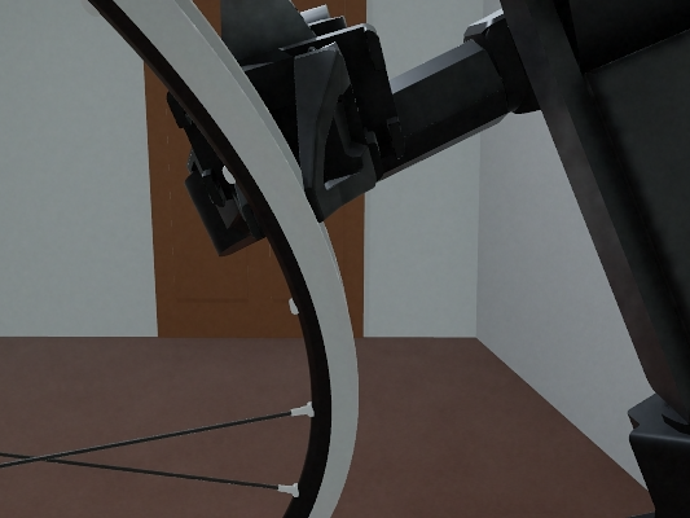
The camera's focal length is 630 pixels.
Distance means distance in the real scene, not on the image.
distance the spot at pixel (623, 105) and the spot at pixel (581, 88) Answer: 13 millimeters
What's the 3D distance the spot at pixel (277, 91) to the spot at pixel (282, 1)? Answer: 42 millimeters
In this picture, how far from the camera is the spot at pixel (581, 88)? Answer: 171 millimeters
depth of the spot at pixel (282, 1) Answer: 284 millimeters
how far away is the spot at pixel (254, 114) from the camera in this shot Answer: 197 millimeters
